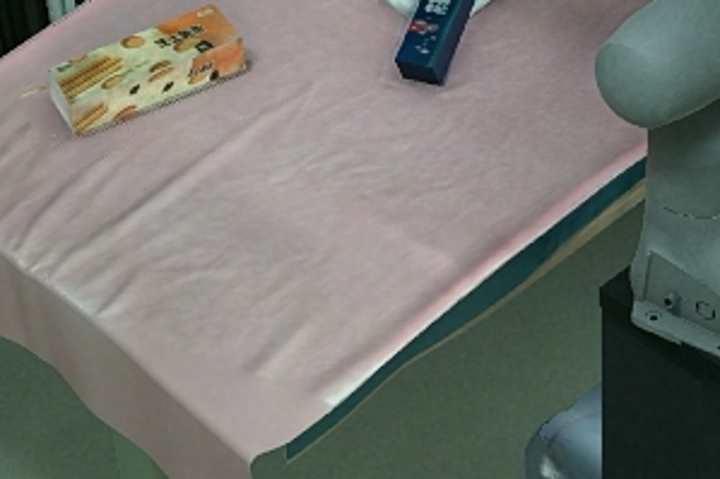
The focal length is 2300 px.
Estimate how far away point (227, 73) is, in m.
2.839
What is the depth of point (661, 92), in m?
2.148
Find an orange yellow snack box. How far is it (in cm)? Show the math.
Location: (205, 54)
Opposite edges: (55, 104), (238, 31)
Span in the image = √((238 - 55)² + (104 - 31)²) = 197 px
Actual span ≈ 24.0 cm
Depth = focal length × actual span / span in the image = 2300 × 24.0 / 197 = 280.2 cm
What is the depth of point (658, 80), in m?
2.145
